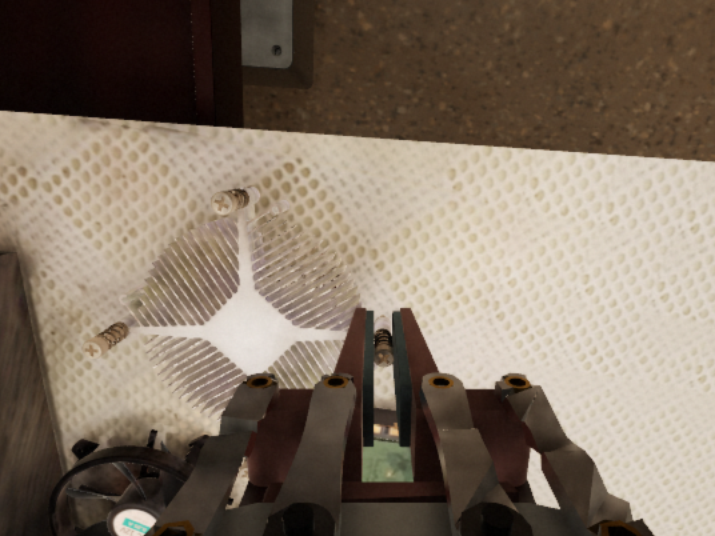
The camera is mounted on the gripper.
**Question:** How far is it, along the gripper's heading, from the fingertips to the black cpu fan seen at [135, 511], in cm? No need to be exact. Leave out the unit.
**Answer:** 3

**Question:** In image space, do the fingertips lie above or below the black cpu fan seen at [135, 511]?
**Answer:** above

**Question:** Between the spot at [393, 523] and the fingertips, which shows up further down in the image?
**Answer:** the spot at [393, 523]

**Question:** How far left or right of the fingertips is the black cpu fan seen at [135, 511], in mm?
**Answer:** 135 to the left

